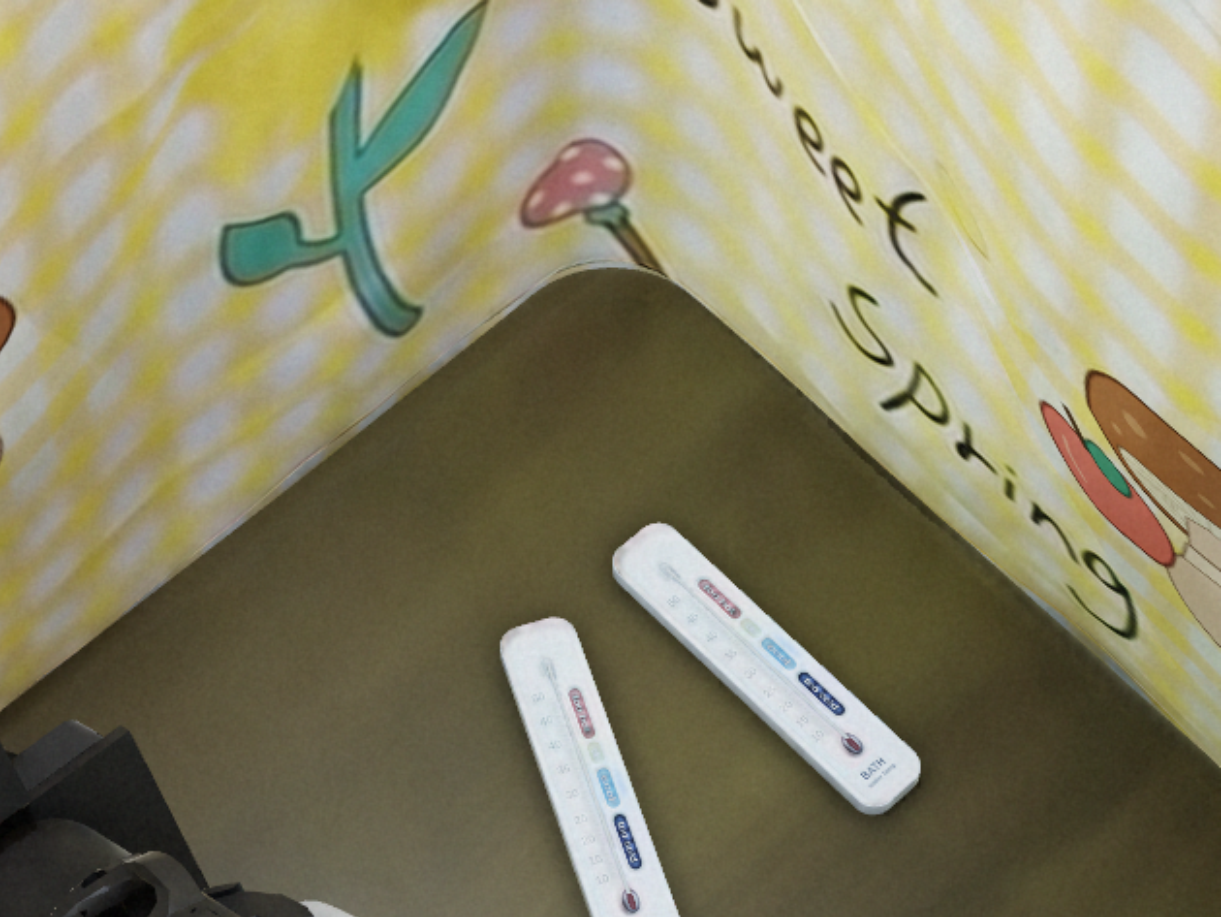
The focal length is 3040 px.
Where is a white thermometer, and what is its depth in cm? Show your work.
Location: (599, 797)
Edge pixels: (554, 810), (631, 783)
Span in the image = √((631 - 554)² + (810 - 783)²) = 82 px
Physical span ≈ 3.0 cm
Depth = focal length · physical span / span in the image = 3040 · 3.0 / 82 = 111.2 cm
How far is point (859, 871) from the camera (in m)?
1.11
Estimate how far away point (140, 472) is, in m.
1.09
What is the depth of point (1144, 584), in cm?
98.6
